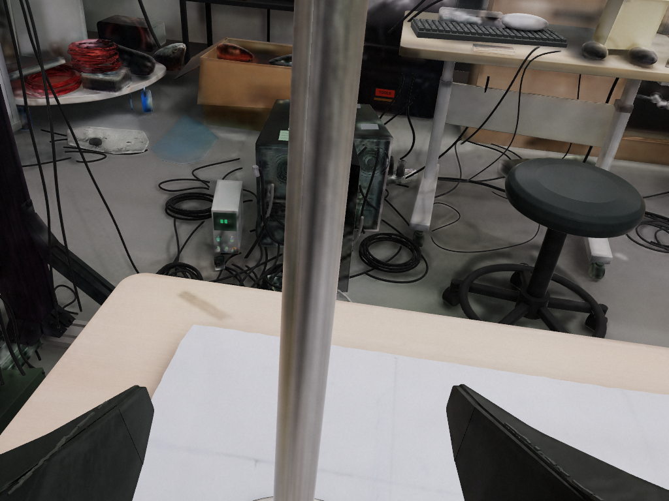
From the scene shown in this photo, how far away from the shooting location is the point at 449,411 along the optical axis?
147mm

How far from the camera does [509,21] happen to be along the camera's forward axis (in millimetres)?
1679

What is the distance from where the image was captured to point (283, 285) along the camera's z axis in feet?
0.624

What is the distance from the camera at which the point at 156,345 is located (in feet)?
1.716

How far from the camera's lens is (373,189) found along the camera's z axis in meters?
1.807

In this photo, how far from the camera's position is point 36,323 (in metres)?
1.318

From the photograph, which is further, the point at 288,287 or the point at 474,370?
the point at 474,370

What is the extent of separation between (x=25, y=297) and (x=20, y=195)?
0.250 m

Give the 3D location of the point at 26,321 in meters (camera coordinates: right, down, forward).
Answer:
(-0.719, 0.167, 1.321)

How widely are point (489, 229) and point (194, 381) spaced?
5.452ft

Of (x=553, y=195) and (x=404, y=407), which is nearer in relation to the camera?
(x=404, y=407)

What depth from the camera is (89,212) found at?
1888 mm

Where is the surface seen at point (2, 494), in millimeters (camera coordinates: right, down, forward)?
(-47, 35, 80)

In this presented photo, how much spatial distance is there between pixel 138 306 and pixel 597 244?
62.88 inches

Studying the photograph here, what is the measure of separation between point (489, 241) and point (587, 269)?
318mm

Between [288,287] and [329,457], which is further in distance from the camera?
[329,457]

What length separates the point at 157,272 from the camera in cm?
159.0
